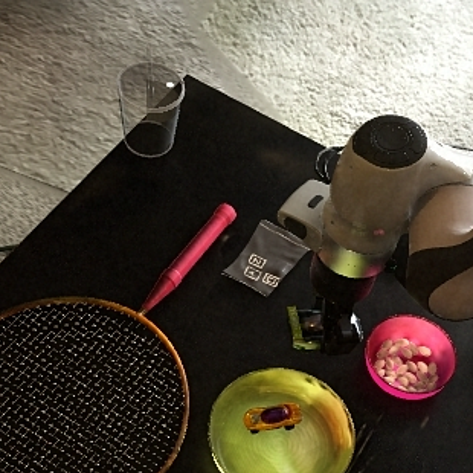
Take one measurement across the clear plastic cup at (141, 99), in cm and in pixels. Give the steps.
Real size ~ 8.5 cm
Opposite edges: (119, 99), (181, 99)
Size in pixels = 181 - 119 = 62 px
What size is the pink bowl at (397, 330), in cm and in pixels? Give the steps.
Real size ~ 12.1 cm
Opposite edges: (376, 324), (441, 389)
Size in pixels = sqrt((441 - 376)**2 + (389 - 324)**2) = 92 px
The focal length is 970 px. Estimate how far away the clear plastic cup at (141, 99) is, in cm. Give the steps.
Depth = focal length * real size / size in pixels = 970 * 8.5 / 62 = 133.0 cm
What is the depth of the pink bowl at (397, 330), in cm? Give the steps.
Depth = focal length * real size / size in pixels = 970 * 12.1 / 92 = 127.6 cm
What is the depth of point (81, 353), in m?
1.23
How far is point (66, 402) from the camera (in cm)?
119.4
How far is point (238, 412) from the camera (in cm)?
122.4
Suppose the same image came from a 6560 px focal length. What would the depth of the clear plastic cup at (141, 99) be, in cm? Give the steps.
Depth = focal length * real size / size in pixels = 6560 * 8.5 / 62 = 899.4 cm
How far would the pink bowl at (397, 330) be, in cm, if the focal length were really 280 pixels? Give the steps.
Depth = focal length * real size / size in pixels = 280 * 12.1 / 92 = 36.8 cm
